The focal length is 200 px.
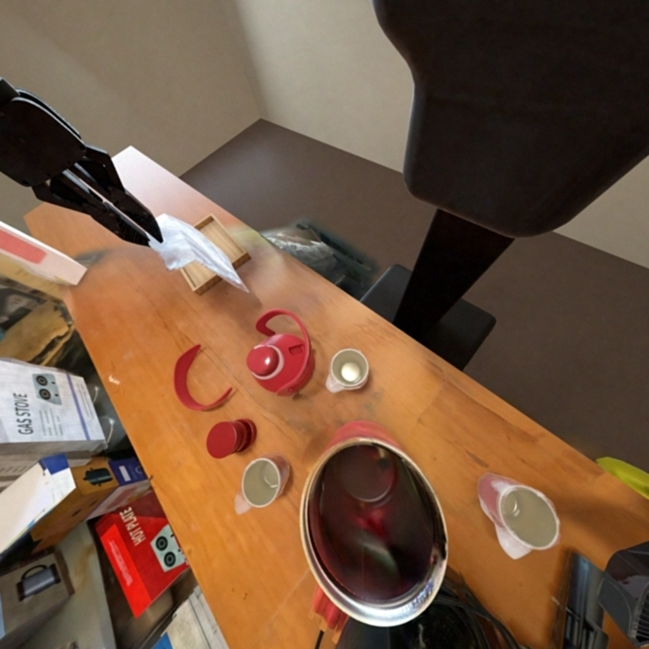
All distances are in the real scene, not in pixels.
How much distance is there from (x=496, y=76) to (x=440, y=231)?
1.084ft

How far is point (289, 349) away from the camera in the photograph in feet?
1.350

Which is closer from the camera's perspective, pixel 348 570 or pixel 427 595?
pixel 427 595

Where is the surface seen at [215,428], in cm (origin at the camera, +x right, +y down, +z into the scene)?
(-19.2, 18.3, 35.4)

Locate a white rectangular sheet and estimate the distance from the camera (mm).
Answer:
(178,246), 328 mm

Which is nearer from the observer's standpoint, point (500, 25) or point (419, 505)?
point (500, 25)

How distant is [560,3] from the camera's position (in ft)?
0.307

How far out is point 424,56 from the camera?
143 millimetres

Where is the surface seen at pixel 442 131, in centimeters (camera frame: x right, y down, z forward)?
(10.3, -17.0, 17.6)

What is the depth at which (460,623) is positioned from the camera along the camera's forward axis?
0.848 ft

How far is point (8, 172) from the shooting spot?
0.202 m

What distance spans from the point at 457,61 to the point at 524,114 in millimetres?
58

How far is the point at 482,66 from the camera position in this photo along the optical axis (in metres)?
0.129

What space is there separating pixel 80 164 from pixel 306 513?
468 millimetres

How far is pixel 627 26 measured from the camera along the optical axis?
0.088 m

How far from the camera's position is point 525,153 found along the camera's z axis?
15.2cm

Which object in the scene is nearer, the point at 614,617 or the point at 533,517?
the point at 614,617

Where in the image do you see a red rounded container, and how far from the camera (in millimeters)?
(299,367), 396 millimeters

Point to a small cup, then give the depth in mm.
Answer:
[259,493], 338 mm

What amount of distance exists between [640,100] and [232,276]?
47.9 cm
